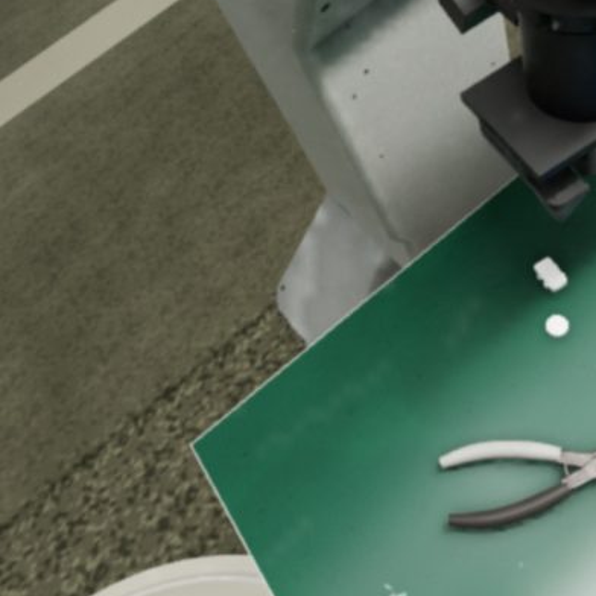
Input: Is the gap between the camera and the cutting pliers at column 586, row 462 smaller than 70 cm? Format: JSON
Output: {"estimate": true}
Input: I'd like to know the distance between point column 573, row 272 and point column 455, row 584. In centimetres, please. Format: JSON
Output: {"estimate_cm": 21.8}
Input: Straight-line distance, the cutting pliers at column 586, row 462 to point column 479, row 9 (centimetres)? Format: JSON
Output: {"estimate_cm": 27.0}
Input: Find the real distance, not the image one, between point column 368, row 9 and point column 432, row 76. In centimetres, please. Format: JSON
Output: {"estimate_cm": 10.2}
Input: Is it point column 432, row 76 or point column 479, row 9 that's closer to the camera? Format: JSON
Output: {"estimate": "point column 479, row 9"}
